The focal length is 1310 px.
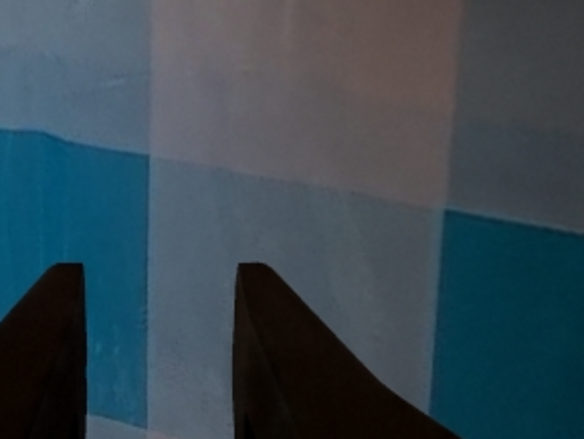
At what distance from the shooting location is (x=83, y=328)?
0.122 m

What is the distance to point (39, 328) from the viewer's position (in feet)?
0.333

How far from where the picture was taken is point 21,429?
82 millimetres

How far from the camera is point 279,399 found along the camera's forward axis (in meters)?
0.092

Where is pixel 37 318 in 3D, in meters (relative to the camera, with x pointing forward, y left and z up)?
(0.104, 0.020, -0.008)

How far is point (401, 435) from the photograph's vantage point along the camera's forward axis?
84 mm

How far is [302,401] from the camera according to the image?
0.291 feet

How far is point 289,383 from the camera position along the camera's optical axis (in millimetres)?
92

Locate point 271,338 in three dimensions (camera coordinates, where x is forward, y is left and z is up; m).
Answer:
(0.101, 0.002, -0.009)

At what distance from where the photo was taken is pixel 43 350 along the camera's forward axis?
97 millimetres

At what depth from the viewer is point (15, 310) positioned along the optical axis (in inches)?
4.18
